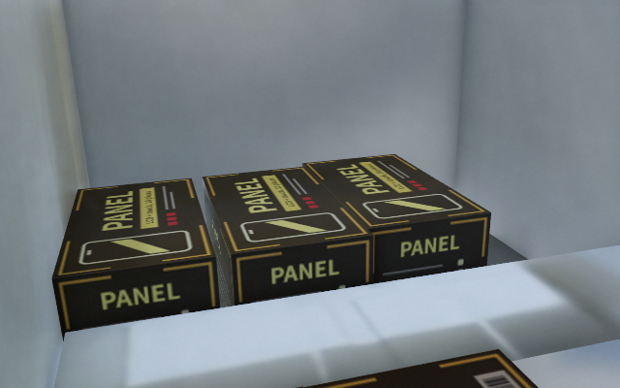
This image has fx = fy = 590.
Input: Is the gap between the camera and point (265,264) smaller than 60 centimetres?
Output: yes
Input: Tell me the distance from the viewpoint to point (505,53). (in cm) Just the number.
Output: 55.8
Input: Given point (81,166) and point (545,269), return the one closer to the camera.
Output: point (545,269)
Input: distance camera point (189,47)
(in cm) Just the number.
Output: 55.4
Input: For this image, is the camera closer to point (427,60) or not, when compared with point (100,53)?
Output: no
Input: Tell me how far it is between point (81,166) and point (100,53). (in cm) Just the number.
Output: 10.4
